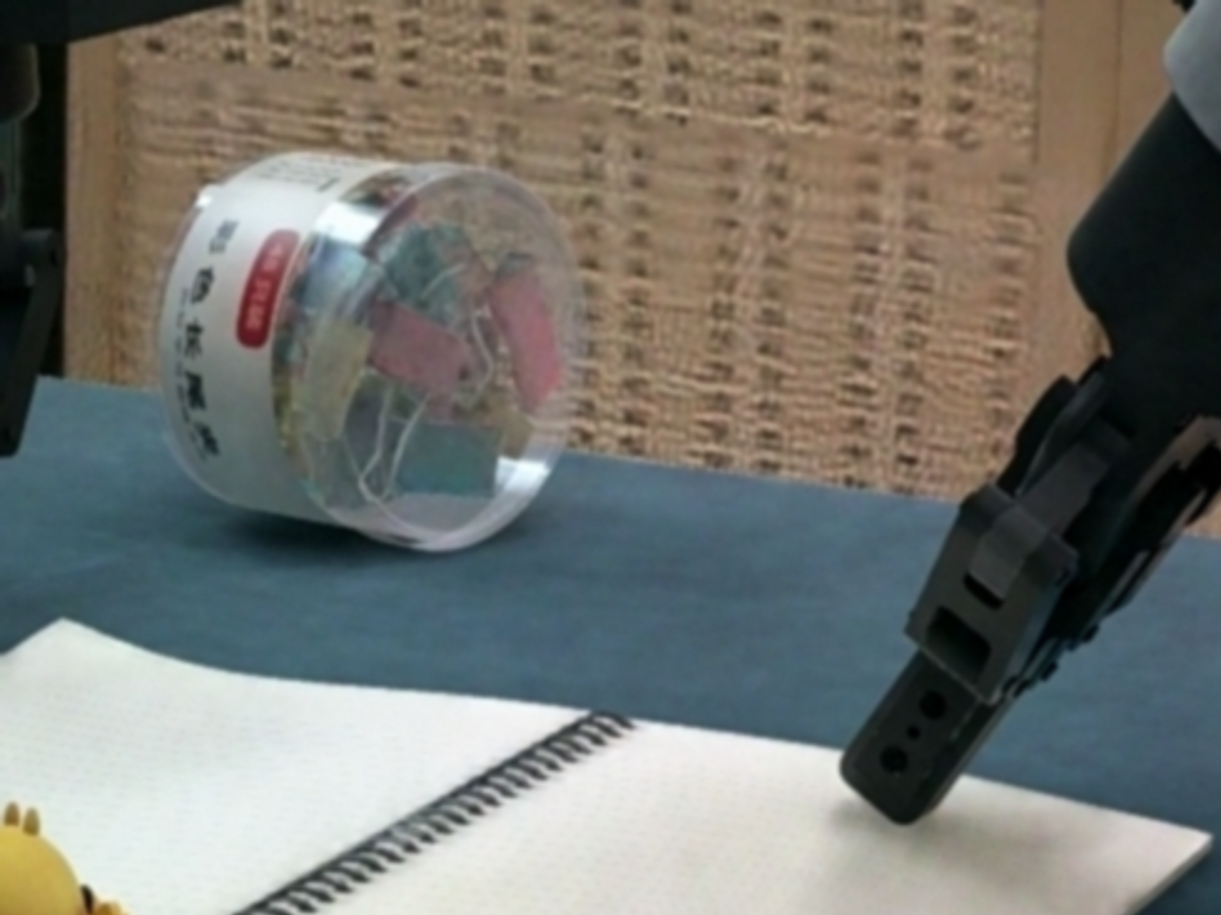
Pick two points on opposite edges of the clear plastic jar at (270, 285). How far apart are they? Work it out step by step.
Actual size ~ 9.4 cm
Edges: (236, 503), (292, 152)
Size in the image = sqrt((292 - 236)**2 + (503 - 152)**2) = 355 px
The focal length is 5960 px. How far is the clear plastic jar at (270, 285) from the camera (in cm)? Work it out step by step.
Distance = focal length * actual size / size in the image = 5960 * 9.4 / 355 = 157.8 cm
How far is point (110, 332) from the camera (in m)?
2.51
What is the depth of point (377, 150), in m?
2.43
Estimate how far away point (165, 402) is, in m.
1.57
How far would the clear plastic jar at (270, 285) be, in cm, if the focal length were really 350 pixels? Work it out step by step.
Distance = focal length * actual size / size in the image = 350 * 9.4 / 355 = 9.3 cm
